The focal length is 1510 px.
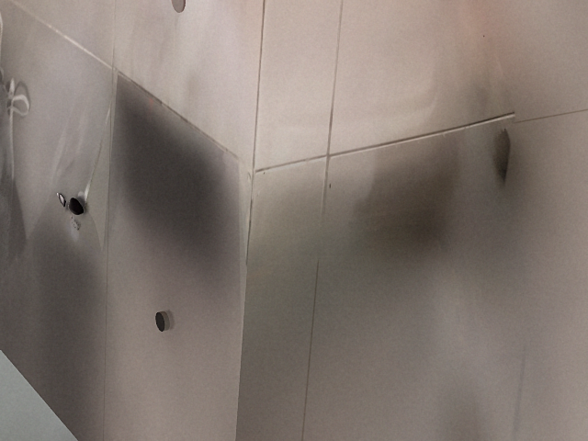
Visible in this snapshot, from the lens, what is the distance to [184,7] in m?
2.716

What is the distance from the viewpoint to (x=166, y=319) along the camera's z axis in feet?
9.812

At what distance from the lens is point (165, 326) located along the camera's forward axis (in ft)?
9.815

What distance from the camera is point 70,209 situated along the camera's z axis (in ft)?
10.733

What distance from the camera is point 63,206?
10.989 feet

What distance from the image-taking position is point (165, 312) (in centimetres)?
299.9

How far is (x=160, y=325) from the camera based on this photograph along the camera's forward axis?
9.865 feet
